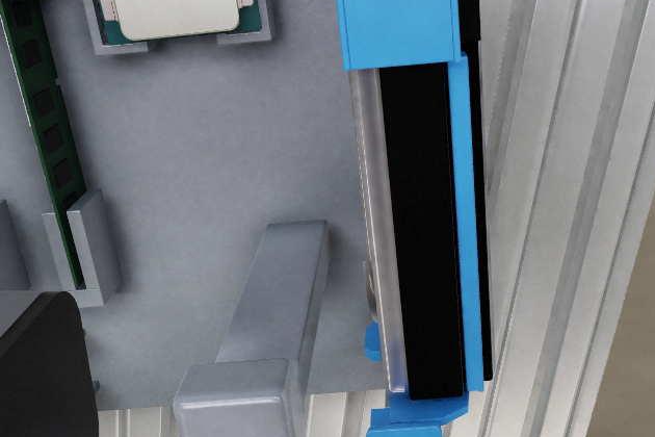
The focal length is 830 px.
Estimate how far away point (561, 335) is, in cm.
35.4
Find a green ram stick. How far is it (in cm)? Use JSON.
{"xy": [63, 160], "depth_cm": 29.7}
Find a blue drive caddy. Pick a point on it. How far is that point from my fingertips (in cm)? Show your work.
Where the fingertips would meet: pixel (381, 374), depth ≈ 8.8 cm
Blue drive caddy: pixel (430, 18), depth ≈ 14.3 cm
Forward = object depth - fingertip depth = 14.3 - 8.8 = 5.5 cm
Right of the fingertips ≈ 0.7 cm
Down from the fingertips ≈ -5.4 cm
Straight-line distance = √(forward² + right² + down²) = √(5.5² + 0.7² + (-5.4)²) = 7.7 cm
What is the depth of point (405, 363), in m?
0.174
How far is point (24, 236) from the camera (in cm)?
32.4
